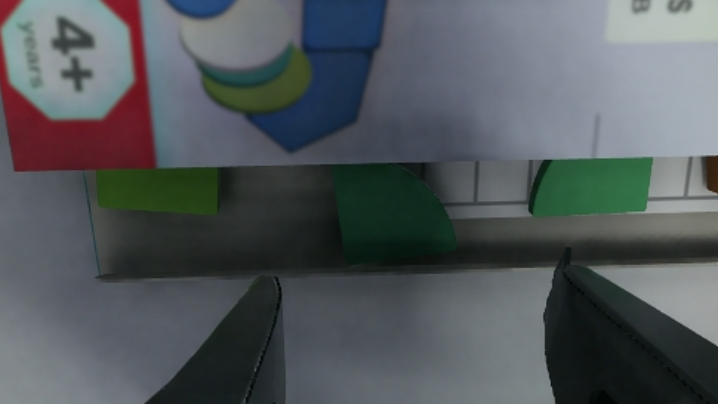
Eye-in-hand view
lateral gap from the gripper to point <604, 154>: Right: 0.034 m.
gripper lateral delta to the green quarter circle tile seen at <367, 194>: Left: 0.006 m.
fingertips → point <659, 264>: 0.068 m.
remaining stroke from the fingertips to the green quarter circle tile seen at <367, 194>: 0.040 m.
